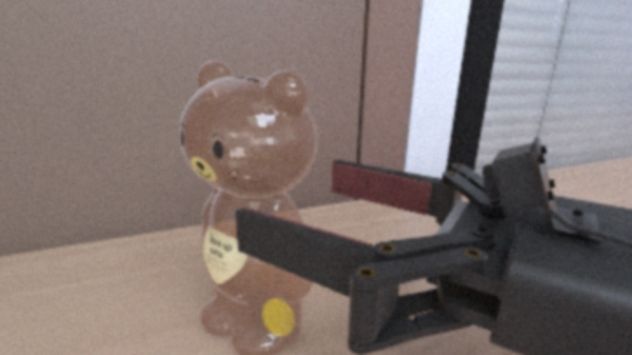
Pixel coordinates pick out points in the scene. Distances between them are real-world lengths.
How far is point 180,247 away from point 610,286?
35.1cm

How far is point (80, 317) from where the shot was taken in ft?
0.975

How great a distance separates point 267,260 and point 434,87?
1.279 ft

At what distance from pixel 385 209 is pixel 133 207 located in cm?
27.6

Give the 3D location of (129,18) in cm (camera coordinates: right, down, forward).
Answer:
(-15.9, -13.8, 37.0)

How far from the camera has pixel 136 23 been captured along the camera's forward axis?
37.3 cm

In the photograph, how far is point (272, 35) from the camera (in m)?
0.415

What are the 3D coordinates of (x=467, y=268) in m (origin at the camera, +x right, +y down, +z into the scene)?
(0.059, 0.035, 0.144)

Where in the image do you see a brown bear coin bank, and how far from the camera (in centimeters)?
[242, 133], 20.2 centimeters

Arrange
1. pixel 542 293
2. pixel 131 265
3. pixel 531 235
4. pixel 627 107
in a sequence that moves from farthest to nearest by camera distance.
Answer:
pixel 627 107, pixel 131 265, pixel 531 235, pixel 542 293

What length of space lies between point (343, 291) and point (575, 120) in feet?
2.226

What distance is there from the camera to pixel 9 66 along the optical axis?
1.163ft

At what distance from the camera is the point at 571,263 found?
0.134 meters

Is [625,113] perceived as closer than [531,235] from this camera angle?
No

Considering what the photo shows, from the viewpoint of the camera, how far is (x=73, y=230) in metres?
0.412

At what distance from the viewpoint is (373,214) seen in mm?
459

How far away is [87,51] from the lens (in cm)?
36.8

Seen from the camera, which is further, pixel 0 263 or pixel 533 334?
pixel 0 263
